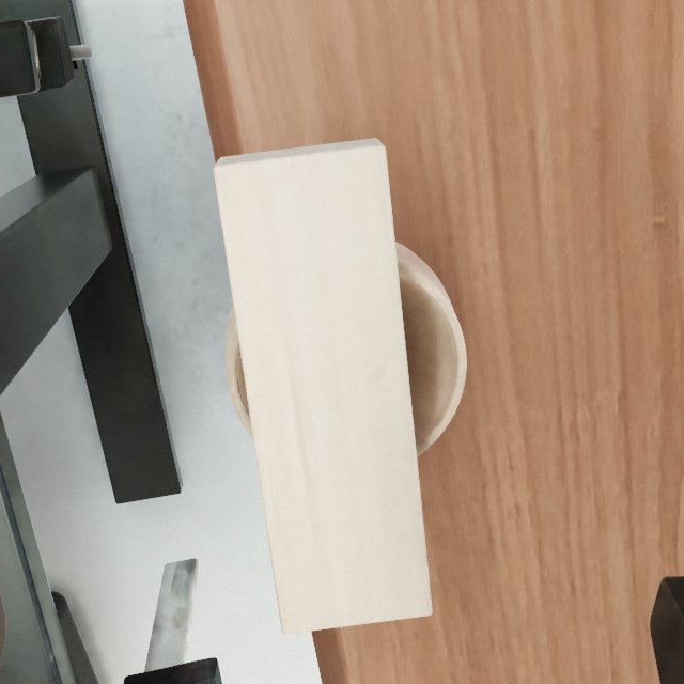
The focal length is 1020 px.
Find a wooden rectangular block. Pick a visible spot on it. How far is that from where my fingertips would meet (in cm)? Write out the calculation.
Where the fingertips would meet: at (328, 603), depth ≈ 13.7 cm
Wooden rectangular block: at (295, 276), depth ≈ 17.6 cm
Ahead = object depth - fingertip depth = 17.6 - 13.7 = 3.9 cm
Right of the fingertips ≈ -0.5 cm
Down from the fingertips ≈ -4.6 cm
Straight-line distance = sqrt(ahead^2 + right^2 + down^2) = sqrt(3.9^2 + (-0.5)^2 + (-4.6)^2) = 6.1 cm
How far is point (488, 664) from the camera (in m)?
0.300
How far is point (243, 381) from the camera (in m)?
0.205
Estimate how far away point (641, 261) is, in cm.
26.8
